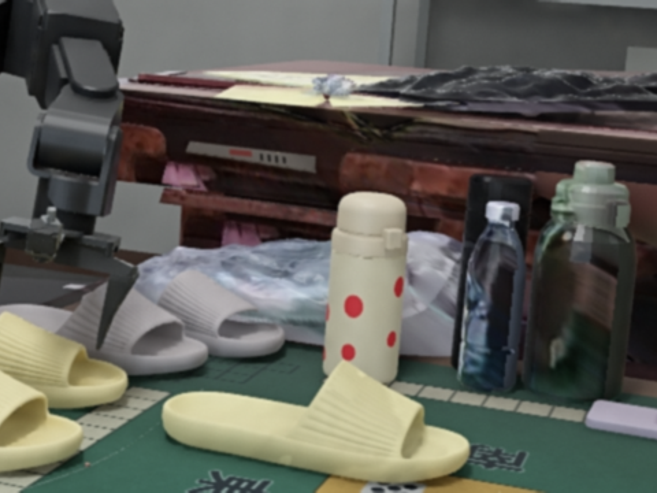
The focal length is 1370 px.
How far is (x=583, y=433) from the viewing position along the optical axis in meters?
1.258

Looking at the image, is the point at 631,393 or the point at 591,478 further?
the point at 631,393

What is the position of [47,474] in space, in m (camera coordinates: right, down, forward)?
(-0.217, 0.176, 1.053)

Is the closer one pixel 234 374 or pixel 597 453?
pixel 597 453

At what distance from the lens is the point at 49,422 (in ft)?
3.660

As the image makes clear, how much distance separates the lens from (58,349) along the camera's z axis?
1215mm

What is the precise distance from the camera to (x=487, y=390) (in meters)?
1.359

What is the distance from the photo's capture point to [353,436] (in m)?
1.091

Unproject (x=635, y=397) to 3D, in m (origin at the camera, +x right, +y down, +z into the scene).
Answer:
(0.308, 0.152, 1.385)

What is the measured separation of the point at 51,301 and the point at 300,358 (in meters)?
0.370

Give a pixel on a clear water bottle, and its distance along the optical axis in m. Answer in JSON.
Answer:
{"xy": [482, 367], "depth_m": 1.353}

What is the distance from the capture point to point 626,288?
4.375 ft

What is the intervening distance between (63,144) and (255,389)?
0.992 ft

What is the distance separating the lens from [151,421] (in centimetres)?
119.9

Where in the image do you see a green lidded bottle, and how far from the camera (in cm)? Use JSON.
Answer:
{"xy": [586, 373], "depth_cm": 133.4}

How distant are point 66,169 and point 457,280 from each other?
1.486ft

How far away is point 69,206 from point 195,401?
0.669 feet

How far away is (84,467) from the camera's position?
107.2 cm

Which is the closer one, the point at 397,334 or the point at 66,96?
the point at 66,96
